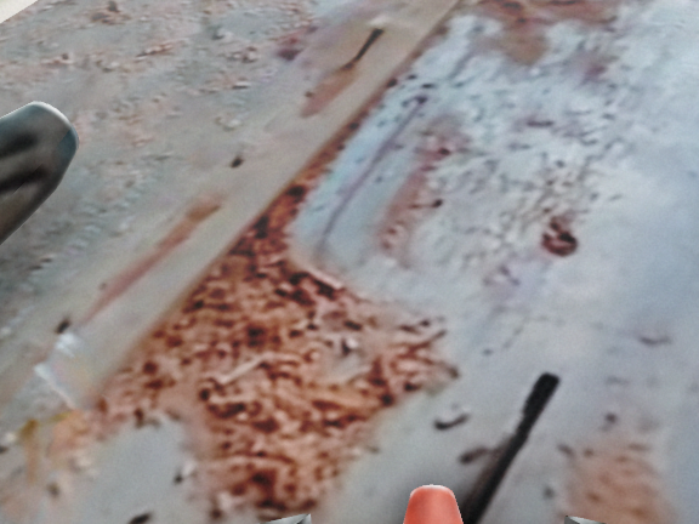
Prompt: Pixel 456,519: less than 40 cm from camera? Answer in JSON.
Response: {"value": true}

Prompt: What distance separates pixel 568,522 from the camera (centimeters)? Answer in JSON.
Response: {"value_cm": 21.7}

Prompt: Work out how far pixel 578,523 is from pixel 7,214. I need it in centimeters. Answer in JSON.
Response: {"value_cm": 24.9}

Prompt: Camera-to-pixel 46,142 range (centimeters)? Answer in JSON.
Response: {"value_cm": 38.3}

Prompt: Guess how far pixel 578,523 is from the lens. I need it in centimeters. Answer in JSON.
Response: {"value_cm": 20.4}

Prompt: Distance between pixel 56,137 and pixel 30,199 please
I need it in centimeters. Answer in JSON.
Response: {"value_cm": 2.7}

